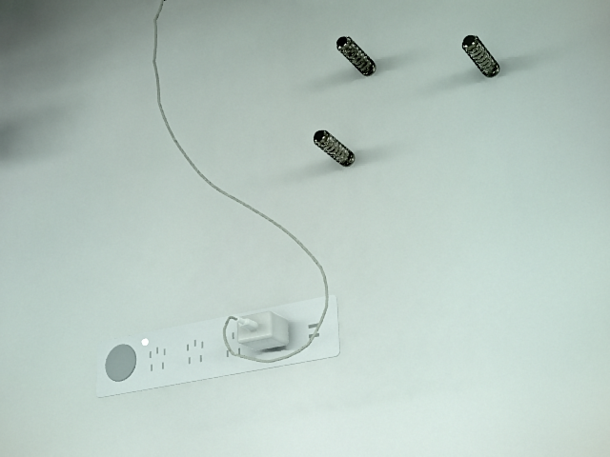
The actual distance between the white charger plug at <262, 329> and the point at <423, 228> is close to 0.167 metres.
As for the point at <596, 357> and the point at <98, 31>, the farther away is the point at <98, 31>.
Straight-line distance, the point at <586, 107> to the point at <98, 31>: 0.573 metres.
